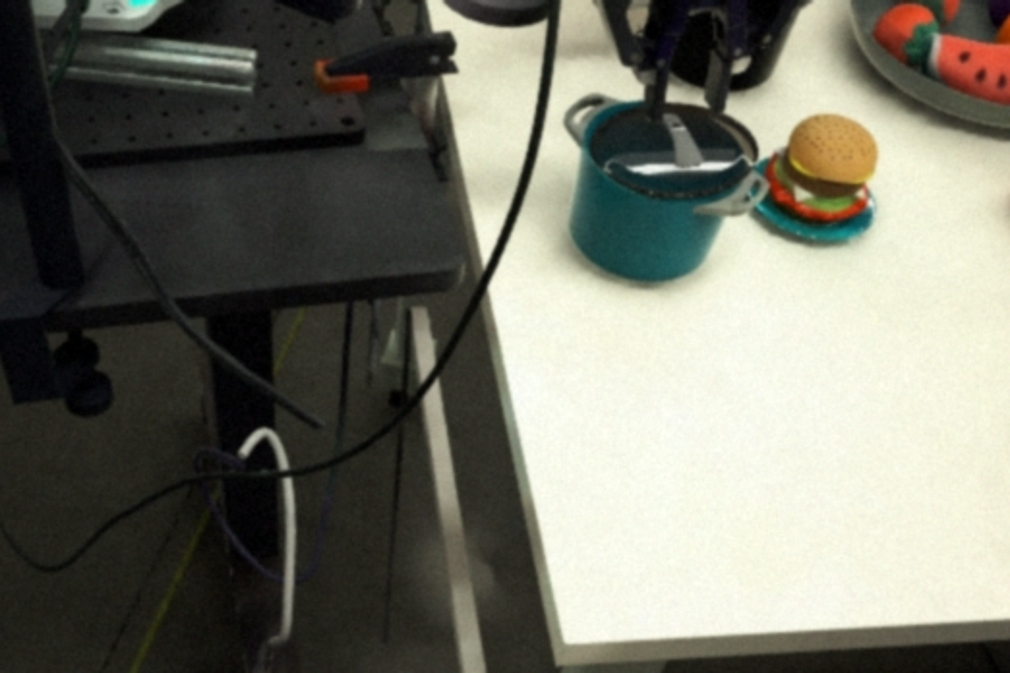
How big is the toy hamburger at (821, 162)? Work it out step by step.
Real span ≈ 8.0 cm
Edge pixels: (808, 223), (832, 114)
Apparent span = √((832 - 808)² + (223 - 114)²) = 112 px
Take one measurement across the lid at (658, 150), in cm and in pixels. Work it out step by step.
Real span ≈ 11.2 cm
Edge pixels: (590, 150), (757, 150)
Apparent span = 757 - 590 = 167 px
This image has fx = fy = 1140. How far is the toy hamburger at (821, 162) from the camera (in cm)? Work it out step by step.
Distance = focal length × real span / apparent span = 1140 × 8.0 / 112 = 81.4 cm
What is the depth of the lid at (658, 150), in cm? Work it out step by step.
Distance = focal length × real span / apparent span = 1140 × 11.2 / 167 = 76.5 cm
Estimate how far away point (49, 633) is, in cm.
145.9
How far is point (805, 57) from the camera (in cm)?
101.9
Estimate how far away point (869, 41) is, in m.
0.98
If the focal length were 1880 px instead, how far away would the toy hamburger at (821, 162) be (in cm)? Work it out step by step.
Distance = focal length × real span / apparent span = 1880 × 8.0 / 112 = 134.3 cm
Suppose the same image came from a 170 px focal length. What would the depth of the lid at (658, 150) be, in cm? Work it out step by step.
Distance = focal length × real span / apparent span = 170 × 11.2 / 167 = 11.4 cm
